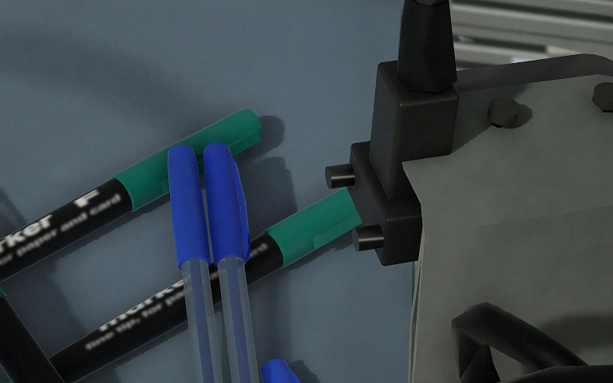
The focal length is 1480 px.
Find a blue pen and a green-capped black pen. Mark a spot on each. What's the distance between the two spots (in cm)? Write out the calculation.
Blue pen: at (210, 372), depth ≈ 40.0 cm
Green-capped black pen: at (145, 322), depth ≈ 41.3 cm
Offset in the image plane ≈ 2.2 cm
Depth offset = 41.3 - 40.0 = 1.3 cm
Distance = √(offset in the image plane² + depth offset²) = √(2.2² + 1.3²) = 2.6 cm
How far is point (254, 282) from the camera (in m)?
0.433
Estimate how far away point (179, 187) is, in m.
0.430
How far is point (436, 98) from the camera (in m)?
0.244
